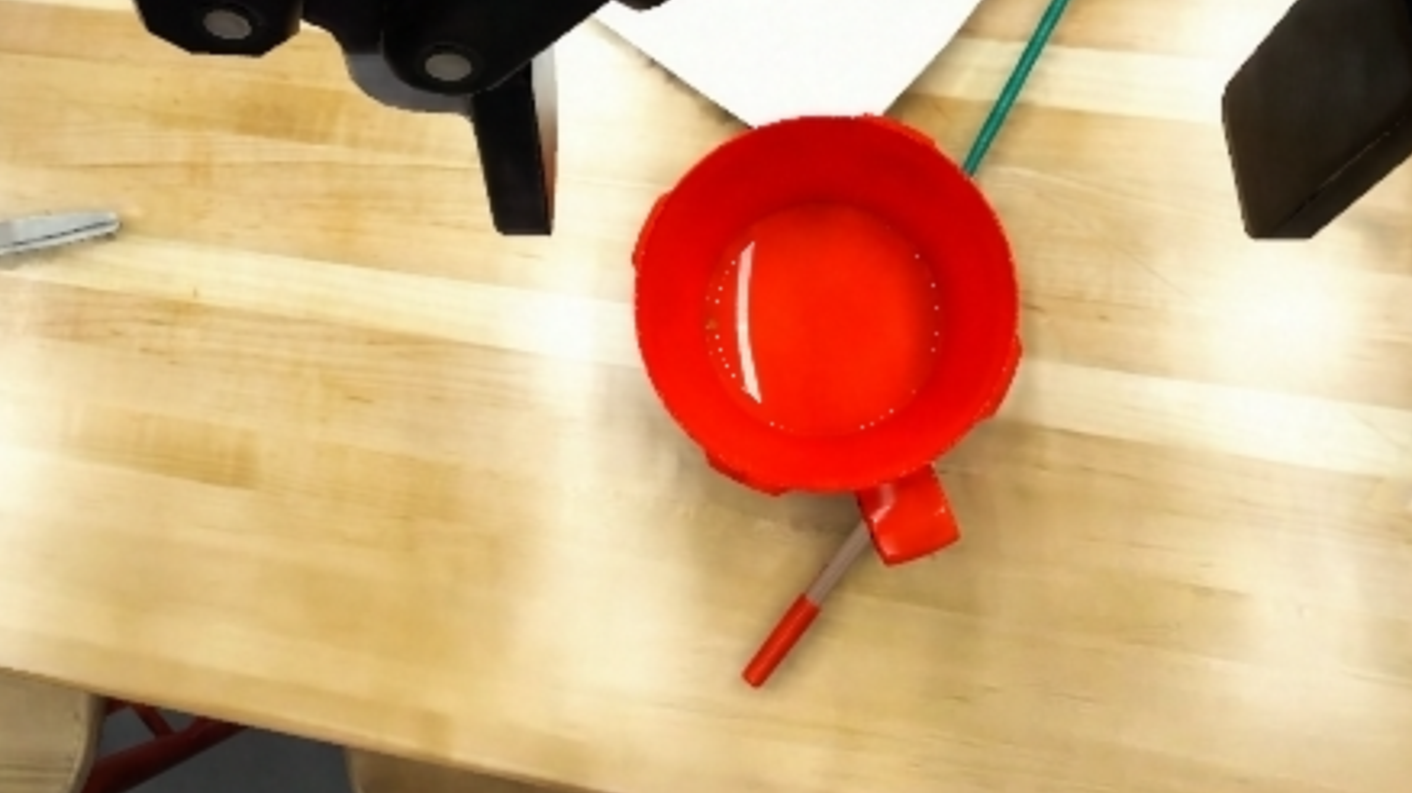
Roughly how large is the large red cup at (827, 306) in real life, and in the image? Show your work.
Actual size: about 14.1 cm
Opposite edges: (651, 208), (1000, 402)
Size in pixels = sqrt((1000 - 651)^2 + (402 - 208)^2) = 399 px
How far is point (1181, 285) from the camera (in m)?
0.509
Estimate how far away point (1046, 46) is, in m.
0.529
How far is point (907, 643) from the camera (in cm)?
51.1
